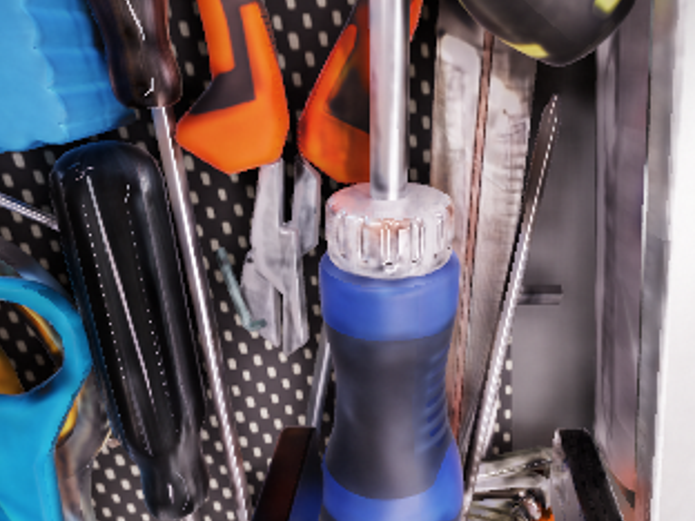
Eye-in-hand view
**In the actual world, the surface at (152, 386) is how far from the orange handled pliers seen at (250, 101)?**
About 3.0 in, straight-line.

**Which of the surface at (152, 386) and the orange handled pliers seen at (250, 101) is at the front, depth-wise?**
Should be the orange handled pliers seen at (250, 101).

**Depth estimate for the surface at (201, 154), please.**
I'd say 5.0 in.

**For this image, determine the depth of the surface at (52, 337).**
I'd estimate 5.9 in.

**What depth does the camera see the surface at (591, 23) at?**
Roughly 3.7 in.

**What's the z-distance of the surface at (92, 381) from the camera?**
I'd say 6.1 in.

